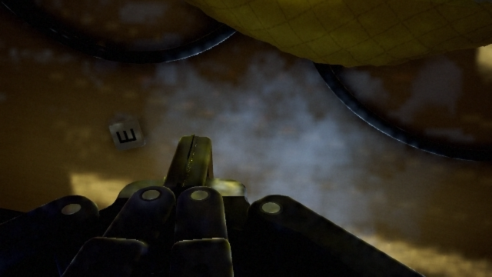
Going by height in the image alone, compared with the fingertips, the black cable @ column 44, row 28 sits higher.
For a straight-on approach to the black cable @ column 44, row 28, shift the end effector 0.094m left and 0.032m up.
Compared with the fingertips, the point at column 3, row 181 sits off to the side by 0.147m left.
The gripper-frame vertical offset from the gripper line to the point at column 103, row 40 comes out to 0.024m up.
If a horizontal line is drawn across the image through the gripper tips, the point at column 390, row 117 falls above it.
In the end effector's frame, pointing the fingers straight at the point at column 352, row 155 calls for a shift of 0.090m right and 0.052m down.
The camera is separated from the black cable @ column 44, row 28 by 0.218m.
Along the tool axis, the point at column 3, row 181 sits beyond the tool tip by 0.099m.
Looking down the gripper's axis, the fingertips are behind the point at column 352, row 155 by 0.104m.
